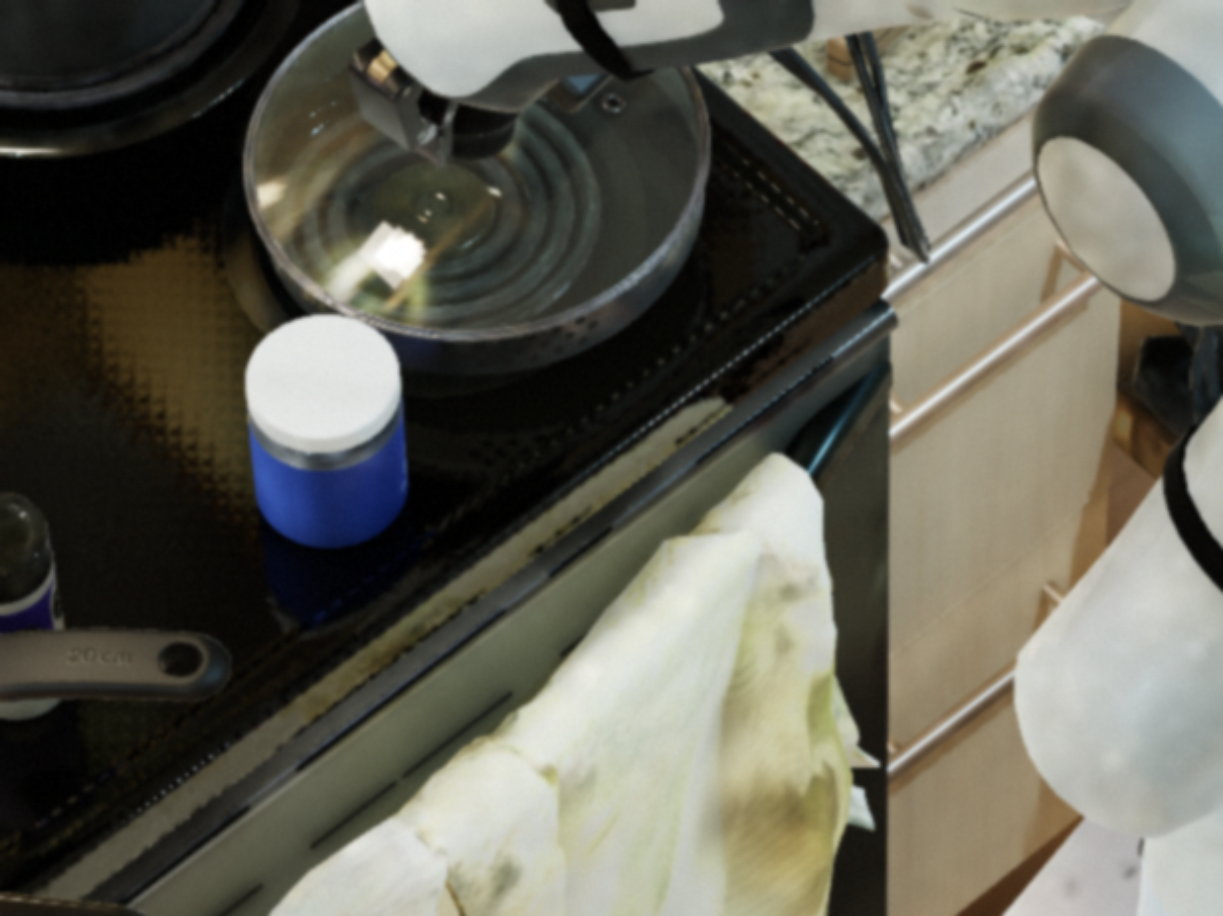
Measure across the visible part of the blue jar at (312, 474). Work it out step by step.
Actual size ~ 6.5 cm
Edges: (255, 481), (405, 463)
Apparent size = sqrt((405 - 255)**2 + (481 - 463)**2) = 151 px
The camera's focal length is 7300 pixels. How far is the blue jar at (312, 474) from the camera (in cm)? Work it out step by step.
Distance from the camera = focal length * actual size / apparent size = 7300 * 6.5 / 151 = 314.2 cm
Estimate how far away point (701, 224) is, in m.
3.252
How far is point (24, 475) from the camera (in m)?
3.170
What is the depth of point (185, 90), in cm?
329.5
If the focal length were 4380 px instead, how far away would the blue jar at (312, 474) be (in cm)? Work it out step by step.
Distance from the camera = focal length * actual size / apparent size = 4380 * 6.5 / 151 = 188.5 cm
